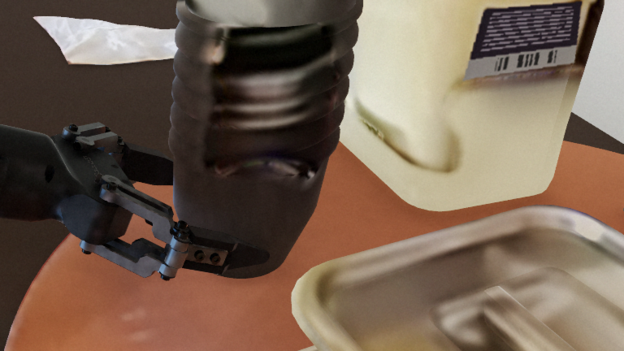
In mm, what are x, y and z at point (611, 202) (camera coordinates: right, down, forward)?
(234, 21, 666)

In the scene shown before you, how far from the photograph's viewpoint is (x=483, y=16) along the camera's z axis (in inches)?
21.75

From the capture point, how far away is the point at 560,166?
718 millimetres

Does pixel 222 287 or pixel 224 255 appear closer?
pixel 224 255

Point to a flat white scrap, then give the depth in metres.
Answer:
(90, 45), 0.934 metres

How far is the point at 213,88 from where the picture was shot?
1.493 ft

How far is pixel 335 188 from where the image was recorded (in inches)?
25.59

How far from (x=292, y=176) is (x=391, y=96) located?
0.162 m

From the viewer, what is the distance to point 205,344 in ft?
1.555

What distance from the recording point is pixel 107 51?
3.056 feet

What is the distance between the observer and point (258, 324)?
494 mm

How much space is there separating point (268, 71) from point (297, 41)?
22mm

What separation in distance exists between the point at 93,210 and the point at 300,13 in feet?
0.593

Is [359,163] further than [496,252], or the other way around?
[359,163]

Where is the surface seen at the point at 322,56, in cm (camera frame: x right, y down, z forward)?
(0.5, -6.3, 44.9)

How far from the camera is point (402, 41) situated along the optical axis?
1.944ft

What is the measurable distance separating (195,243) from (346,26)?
0.142 metres

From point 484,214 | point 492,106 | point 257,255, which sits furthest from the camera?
point 484,214
